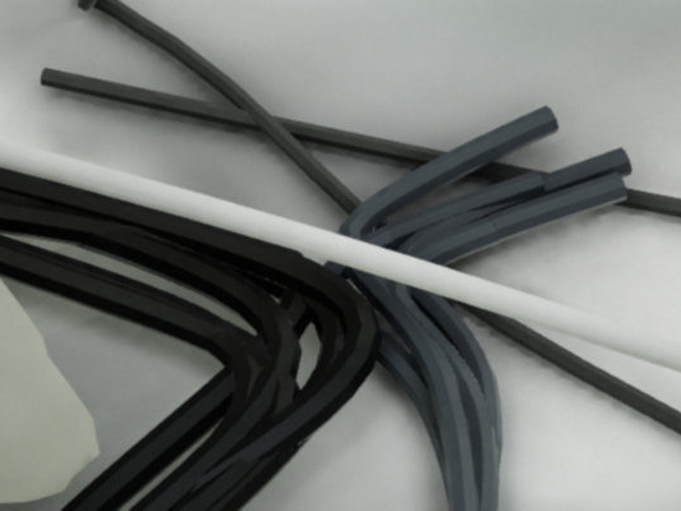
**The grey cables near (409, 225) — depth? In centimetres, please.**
73.7

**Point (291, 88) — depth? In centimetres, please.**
78.7

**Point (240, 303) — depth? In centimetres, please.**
72.5

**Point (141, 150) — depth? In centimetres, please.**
77.6

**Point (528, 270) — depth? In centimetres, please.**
74.3

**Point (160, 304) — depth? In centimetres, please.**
72.5

